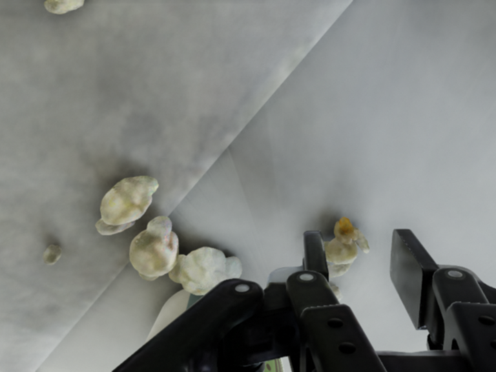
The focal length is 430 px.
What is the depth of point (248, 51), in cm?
14.7
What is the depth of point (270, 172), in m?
0.173
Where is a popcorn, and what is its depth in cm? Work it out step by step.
Location: (157, 253)
Opposite edges: (132, 264), (176, 235)
Span in pixels = sqrt((176 - 132)**2 + (264 - 235)**2) = 53 px
Physical span ~ 2.1 cm
Distance from the camera = focal length * physical span / span in pixels = 430 * 2.1 / 53 = 17.0 cm
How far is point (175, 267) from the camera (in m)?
0.183
